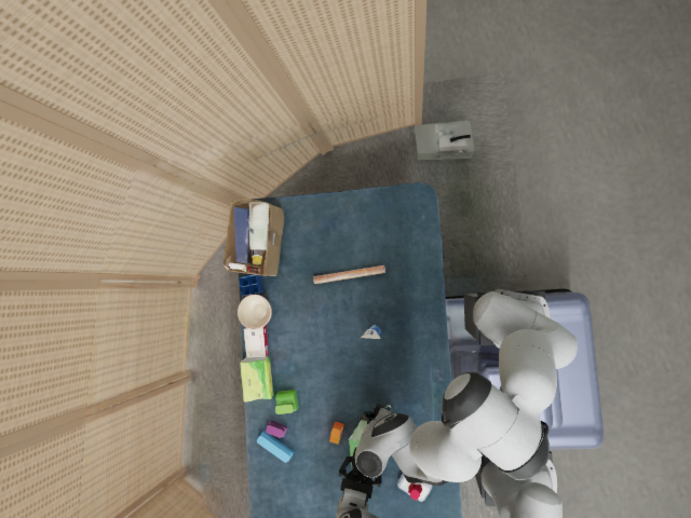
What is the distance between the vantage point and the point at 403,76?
168.7 centimetres

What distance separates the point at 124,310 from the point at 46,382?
16.66 inches

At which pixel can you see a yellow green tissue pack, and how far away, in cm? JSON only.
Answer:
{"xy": [261, 387], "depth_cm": 147.5}

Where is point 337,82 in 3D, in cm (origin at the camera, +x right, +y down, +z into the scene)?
(-2.9, -64.1, 162.5)

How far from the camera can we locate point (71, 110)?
1.073 meters

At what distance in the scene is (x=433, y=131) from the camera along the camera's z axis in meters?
2.151

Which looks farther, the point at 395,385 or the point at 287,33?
the point at 395,385

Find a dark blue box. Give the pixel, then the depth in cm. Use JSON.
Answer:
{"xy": [244, 246], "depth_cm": 143.6}

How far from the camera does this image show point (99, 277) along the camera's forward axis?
1661 millimetres

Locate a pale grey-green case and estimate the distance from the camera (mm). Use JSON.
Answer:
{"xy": [451, 142], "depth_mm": 2135}

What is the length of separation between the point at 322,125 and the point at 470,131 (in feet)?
2.323

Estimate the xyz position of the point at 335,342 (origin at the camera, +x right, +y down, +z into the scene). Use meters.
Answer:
(-0.035, 0.284, 1.520)

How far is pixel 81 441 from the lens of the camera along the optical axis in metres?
1.633

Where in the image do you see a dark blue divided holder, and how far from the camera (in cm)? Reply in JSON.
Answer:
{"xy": [246, 283], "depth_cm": 155.5}

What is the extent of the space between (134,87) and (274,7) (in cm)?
41.4

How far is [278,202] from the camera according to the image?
1.575 meters

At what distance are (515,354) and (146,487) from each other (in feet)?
6.215

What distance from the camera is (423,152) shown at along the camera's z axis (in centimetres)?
215.4

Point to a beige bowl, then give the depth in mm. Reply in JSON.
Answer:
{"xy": [259, 315], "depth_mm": 1559}

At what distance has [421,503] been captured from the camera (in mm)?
1451

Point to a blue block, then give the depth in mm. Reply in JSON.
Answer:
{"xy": [265, 440], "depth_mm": 1500}

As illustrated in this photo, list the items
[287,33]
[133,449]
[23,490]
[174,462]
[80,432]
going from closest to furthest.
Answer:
[287,33] < [23,490] < [80,432] < [133,449] < [174,462]
